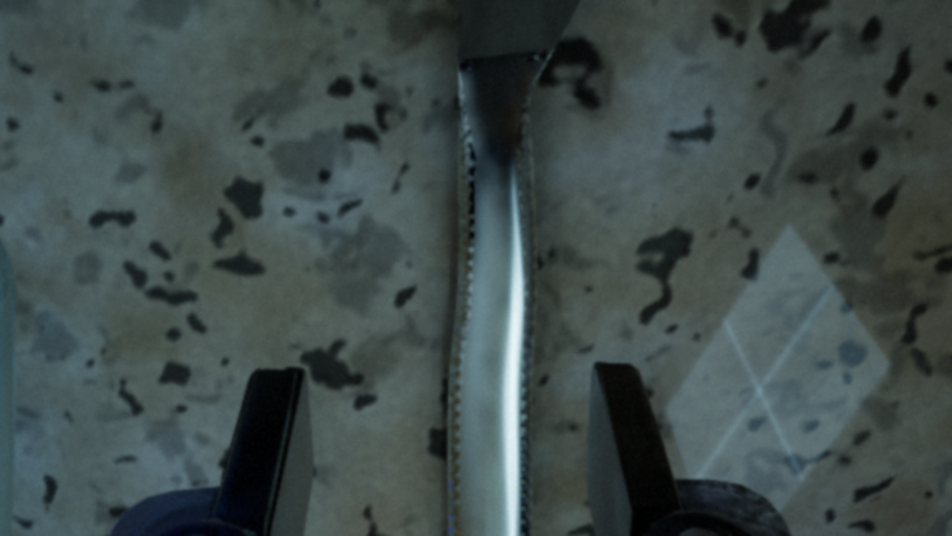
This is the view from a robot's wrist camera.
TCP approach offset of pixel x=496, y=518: 30 millimeters
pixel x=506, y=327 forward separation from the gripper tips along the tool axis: 29 millimeters
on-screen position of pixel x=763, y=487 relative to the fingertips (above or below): below
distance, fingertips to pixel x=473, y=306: 29 millimeters
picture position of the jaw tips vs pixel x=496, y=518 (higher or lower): higher
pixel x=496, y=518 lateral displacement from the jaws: right 10 millimeters
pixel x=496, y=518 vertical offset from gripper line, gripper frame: down 44 millimeters
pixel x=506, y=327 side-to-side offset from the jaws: right 11 millimeters
